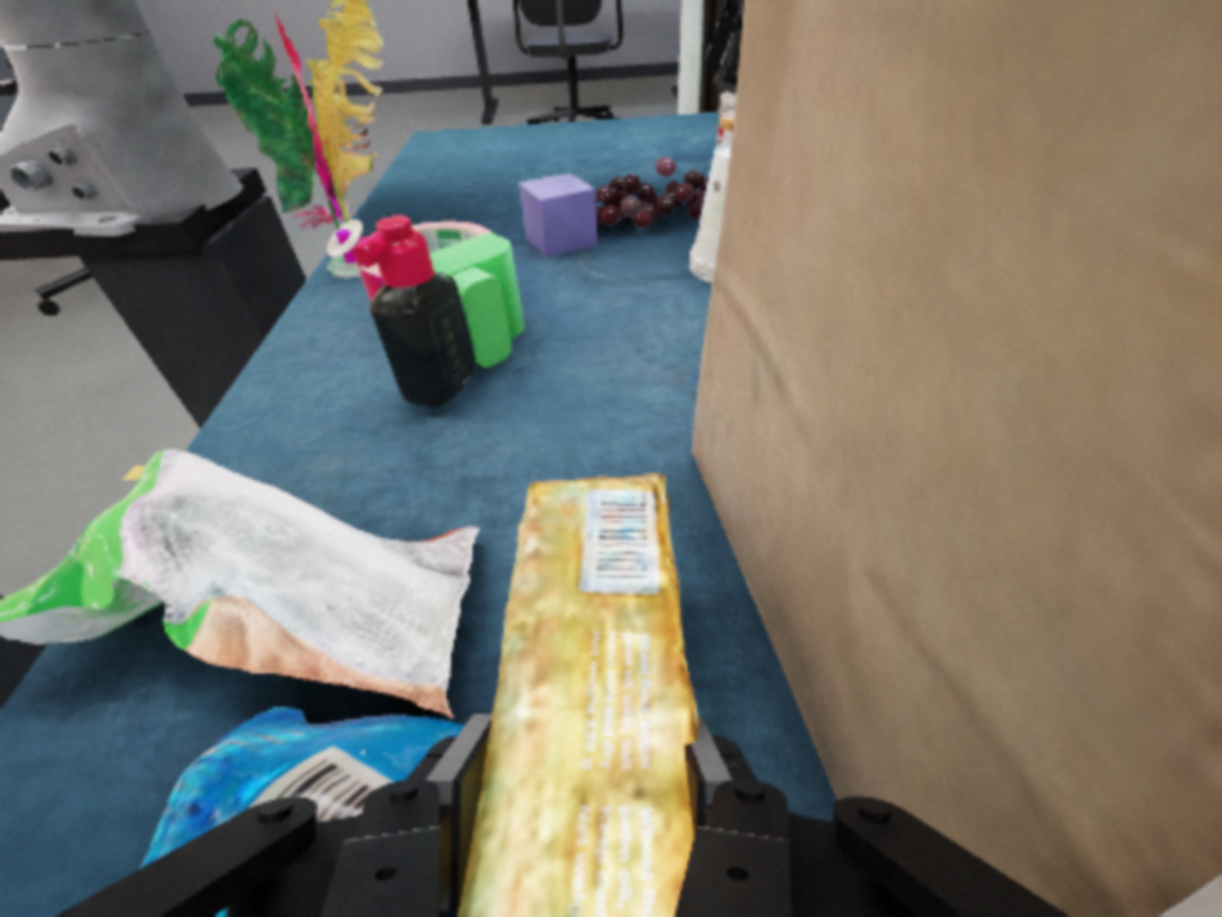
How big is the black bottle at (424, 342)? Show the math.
True size ~ 7.3 cm
Edge pixels: (411, 286), (441, 407)
Apparent size = sqrt((441 - 411)**2 + (407 - 286)**2) = 125 px
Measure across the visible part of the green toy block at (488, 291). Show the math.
True size ~ 7.2 cm
Edge pixels: (465, 241), (510, 339)
Apparent size = sqrt((510 - 465)**2 + (339 - 241)**2) = 108 px
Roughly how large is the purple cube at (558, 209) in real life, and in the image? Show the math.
True size ~ 6.6 cm
Edge pixels: (554, 176), (564, 253)
Apparent size = sqrt((564 - 554)**2 + (253 - 176)**2) = 78 px
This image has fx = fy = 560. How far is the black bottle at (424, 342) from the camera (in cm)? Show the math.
Depth = focal length * true size / apparent size = 560 * 7.3 / 125 = 32.7 cm
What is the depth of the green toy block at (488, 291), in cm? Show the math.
Depth = focal length * true size / apparent size = 560 * 7.2 / 108 = 37.3 cm
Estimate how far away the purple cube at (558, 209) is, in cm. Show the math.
Depth = focal length * true size / apparent size = 560 * 6.6 / 78 = 47.4 cm
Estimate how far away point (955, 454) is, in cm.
9.9
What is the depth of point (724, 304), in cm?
23.0
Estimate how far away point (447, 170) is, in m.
0.702
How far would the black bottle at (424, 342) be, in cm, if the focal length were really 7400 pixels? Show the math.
Depth = focal length * true size / apparent size = 7400 * 7.3 / 125 = 432.2 cm
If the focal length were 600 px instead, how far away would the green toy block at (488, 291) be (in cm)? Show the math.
Depth = focal length * true size / apparent size = 600 * 7.2 / 108 = 40.0 cm
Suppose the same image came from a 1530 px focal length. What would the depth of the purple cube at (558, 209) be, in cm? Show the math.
Depth = focal length * true size / apparent size = 1530 * 6.6 / 78 = 129.5 cm
